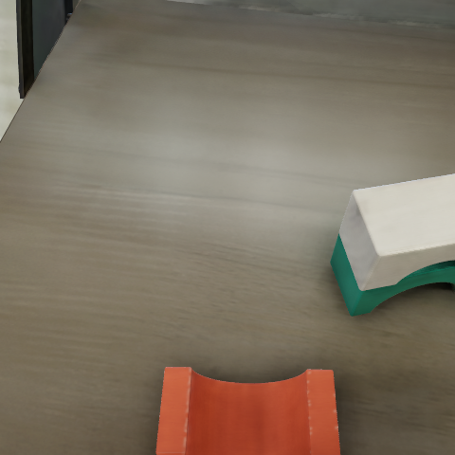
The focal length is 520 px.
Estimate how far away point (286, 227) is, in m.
0.25
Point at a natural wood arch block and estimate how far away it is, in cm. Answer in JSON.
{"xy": [445, 219], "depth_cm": 18.3}
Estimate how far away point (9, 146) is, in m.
0.28
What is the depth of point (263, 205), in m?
0.26
